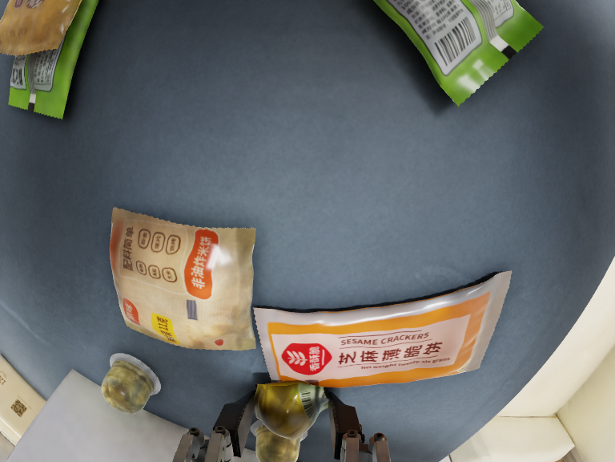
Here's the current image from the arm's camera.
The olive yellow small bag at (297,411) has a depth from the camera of 5.8 inches.
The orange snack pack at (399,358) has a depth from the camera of 6.0 inches.
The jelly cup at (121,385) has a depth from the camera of 6.1 inches.
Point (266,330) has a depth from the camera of 5.9 inches.
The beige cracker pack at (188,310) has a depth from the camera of 5.5 inches.
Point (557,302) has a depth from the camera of 6.4 inches.
